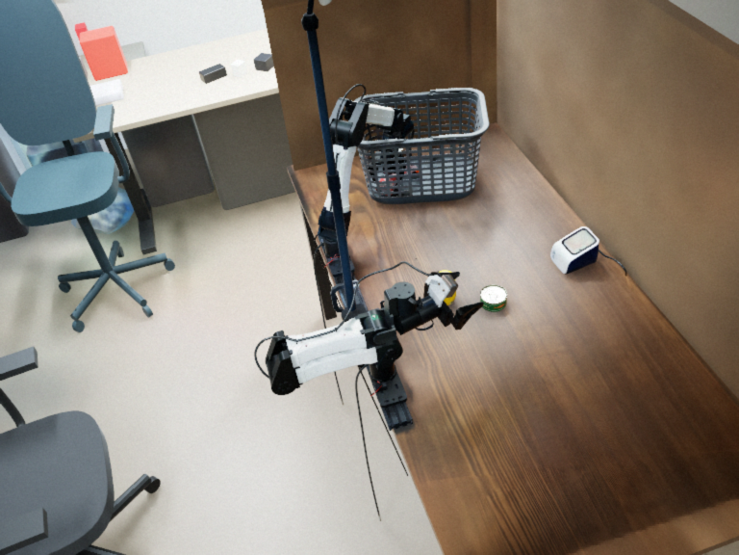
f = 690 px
The blue grey plastic basket at <454, 173> and pixel <239, 66> differ in depth, and the closer of them is the blue grey plastic basket at <454, 173>.
Comparing the scanner at <584, 251> and pixel <320, 176>, the more distant object is pixel <320, 176>.
Between pixel <8, 62> and pixel <611, 533>, the one more in the foreground is pixel <611, 533>.
Pixel <455, 361> has a depth from the camera of 1.81 meters.
The distance from the camera to pixel <720, 540> comes out to 1.40 meters.
The distance from the blue grey plastic basket at <454, 173> to the scanner at <584, 251> is 0.49 meters.
